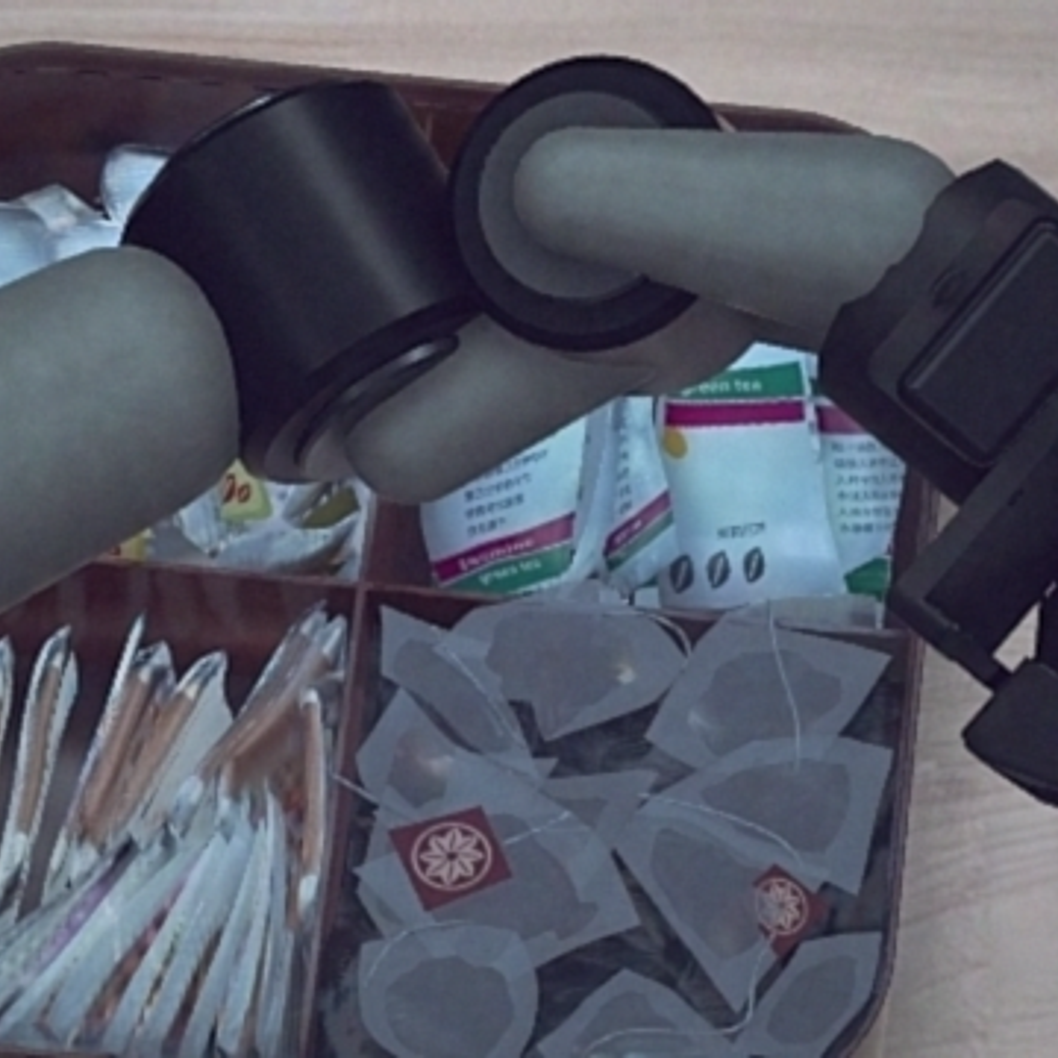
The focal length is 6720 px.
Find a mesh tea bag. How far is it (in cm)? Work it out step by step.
Position in the image: (745, 897)
Opposite edges: (632, 819), (785, 951)
Size in the image = √((785 − 632)² + (951 − 819)²) = 202 px
True size ≈ 4.6 cm
Distance from the camera = focal length × true size / size in the image = 6720 × 4.6 / 202 = 153.0 cm
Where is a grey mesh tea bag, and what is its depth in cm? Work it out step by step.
Position in the image: (818, 818)
Opposite edges: (751, 854), (793, 738)
Size in the image = √((793 − 751)² + (854 − 738)²) = 123 px
True size ≈ 2.9 cm
Distance from the camera = focal length × true size / size in the image = 6720 × 2.9 / 123 = 158.4 cm
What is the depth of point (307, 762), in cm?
150.3
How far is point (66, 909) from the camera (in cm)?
149.3
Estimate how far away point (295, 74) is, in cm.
157.6
